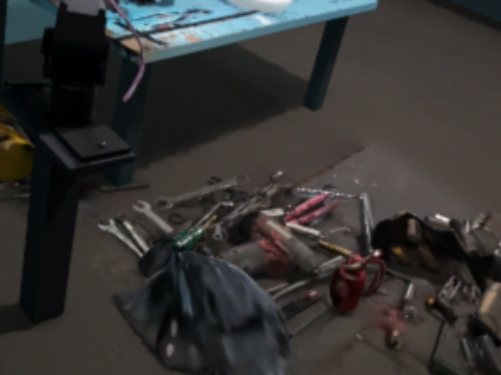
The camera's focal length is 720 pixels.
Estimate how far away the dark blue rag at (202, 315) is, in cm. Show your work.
Real size ≈ 31.1 cm
Opposite edges: (117, 293), (290, 338)
Size in the image = √((290 − 117)² + (338 − 293)²) = 179 px
Depth = focal length × real size / size in the image = 720 × 31.1 / 179 = 125.1 cm
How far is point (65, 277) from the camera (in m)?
1.140
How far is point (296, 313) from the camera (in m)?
1.315
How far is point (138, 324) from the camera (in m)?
1.192
